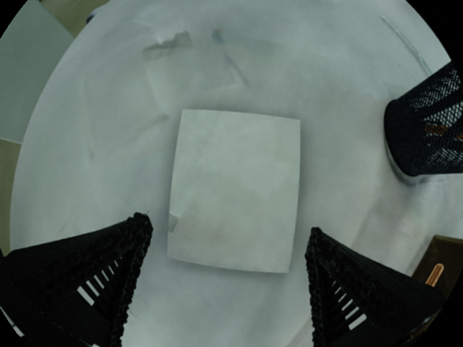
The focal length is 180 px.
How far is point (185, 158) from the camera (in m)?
0.11
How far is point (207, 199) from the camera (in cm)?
10.9
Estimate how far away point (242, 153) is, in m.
0.11
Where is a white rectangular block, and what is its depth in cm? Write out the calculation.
Location: (239, 194)
Endpoints: (171, 184), (297, 196)
Apparent size = √((297 − 171)² + (196 − 184)²) = 127 px
Physical size ≈ 7.8 cm
Depth = focal length × physical size ÷ apparent size = 180 × 7.8 ÷ 127 = 11.1 cm
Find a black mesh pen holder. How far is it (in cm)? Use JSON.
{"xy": [395, 121], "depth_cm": 10.8}
